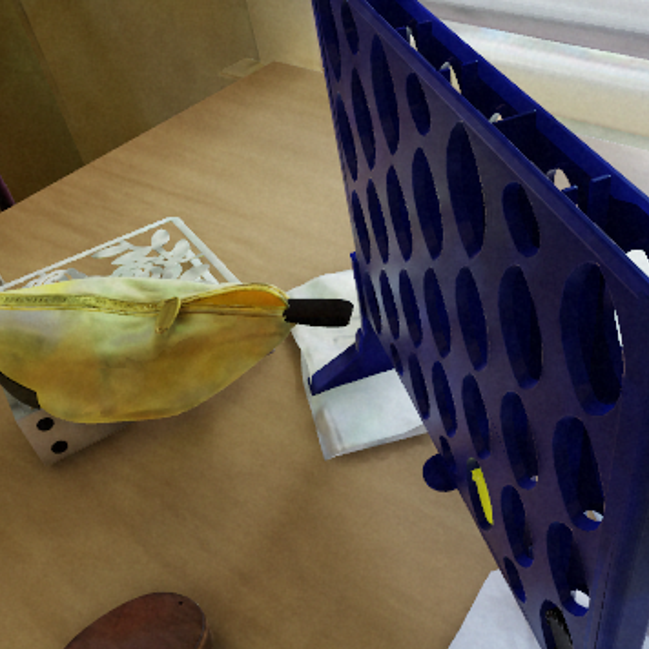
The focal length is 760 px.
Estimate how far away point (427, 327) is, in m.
0.31
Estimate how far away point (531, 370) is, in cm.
25.1
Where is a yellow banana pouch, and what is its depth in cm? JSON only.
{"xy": [163, 354], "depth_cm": 42.5}
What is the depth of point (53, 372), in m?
0.42
